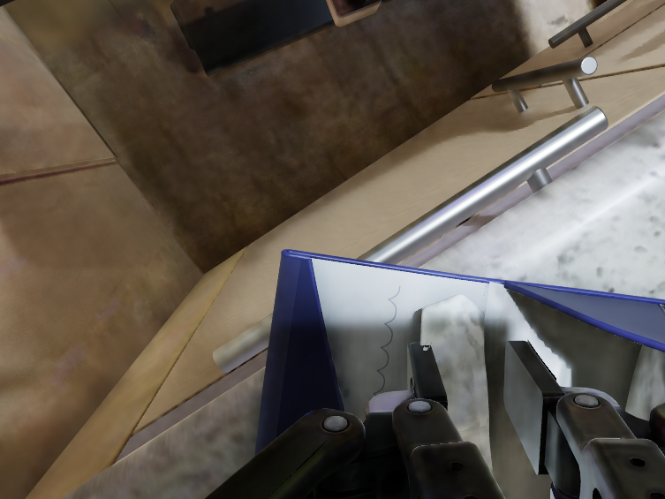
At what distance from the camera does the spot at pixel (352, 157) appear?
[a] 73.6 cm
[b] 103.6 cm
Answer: b
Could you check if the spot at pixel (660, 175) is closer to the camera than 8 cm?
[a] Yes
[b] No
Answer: b
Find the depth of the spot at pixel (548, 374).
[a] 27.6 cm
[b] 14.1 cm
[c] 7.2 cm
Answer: b
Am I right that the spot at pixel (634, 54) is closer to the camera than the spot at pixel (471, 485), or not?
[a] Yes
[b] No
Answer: b
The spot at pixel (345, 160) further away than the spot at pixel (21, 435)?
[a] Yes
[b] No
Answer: a
